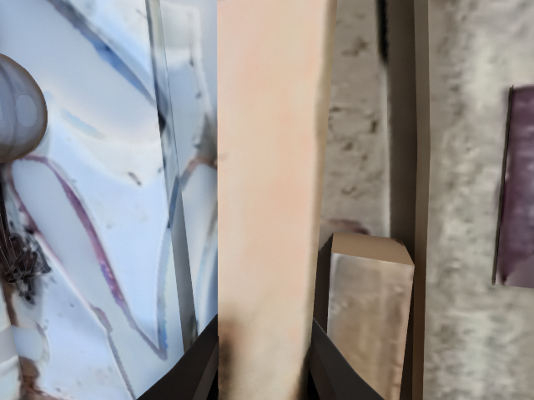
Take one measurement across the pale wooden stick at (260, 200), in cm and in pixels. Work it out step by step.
True span: about 2.6 cm
Opposite edges: (217, 200), (321, 200)
Span in pixels = 321 - 217 = 104 px
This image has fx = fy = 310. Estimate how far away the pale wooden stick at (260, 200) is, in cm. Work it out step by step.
Depth = focal length * true span / span in pixels = 310 * 2.6 / 104 = 7.8 cm
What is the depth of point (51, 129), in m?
0.185
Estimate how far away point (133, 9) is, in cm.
15.8
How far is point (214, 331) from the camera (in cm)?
8.9
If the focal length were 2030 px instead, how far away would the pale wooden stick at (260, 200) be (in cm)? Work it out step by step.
Depth = focal length * true span / span in pixels = 2030 * 2.6 / 104 = 50.8 cm
